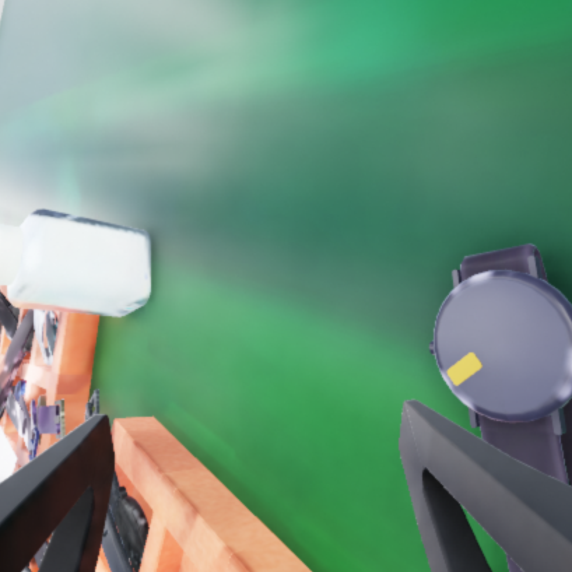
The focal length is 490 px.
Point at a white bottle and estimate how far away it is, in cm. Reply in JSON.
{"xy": [16, 258], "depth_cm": 32.1}
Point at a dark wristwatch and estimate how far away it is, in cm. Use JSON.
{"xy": [522, 403], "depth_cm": 13.9}
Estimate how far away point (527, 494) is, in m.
0.07
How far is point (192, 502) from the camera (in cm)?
24.4
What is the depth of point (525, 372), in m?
0.14
